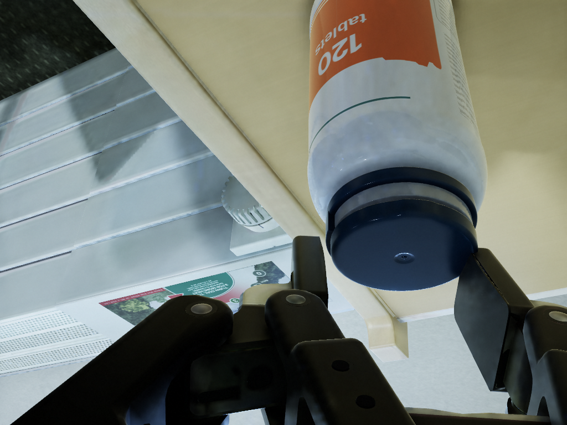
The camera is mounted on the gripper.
What is the depth value of the white pill bottle @ (400, 171)? Roughly is fine. Don't use digits.
=> fifteen centimetres
how far away is pixel (132, 4) from the camera in this shot
Roughly is fine. Don't use digits.
=> twenty-three centimetres
i need the depth for pixel (547, 298)
Roughly is fine. Don't use digits.
=> fifty-one centimetres
between pixel (27, 204) and pixel (339, 171) which is further from camera
=> pixel (27, 204)
6.7 centimetres: is pixel (511, 373) farther than that from the camera? (Y/N)
=> Y
What's the straight distance from the white pill bottle @ (400, 171) over to pixel (27, 204)? Roughly is fine. Don't use digits.
=> seventy-one centimetres
From this vantage point, how far off is pixel (138, 1)? Roughly is fine. Don't use digits.
=> twenty-three centimetres
Not the pixel distance, the real one: how far is pixel (339, 171) from pixel (511, 373)? Roughly is fine. Don't use digits.
=> six centimetres
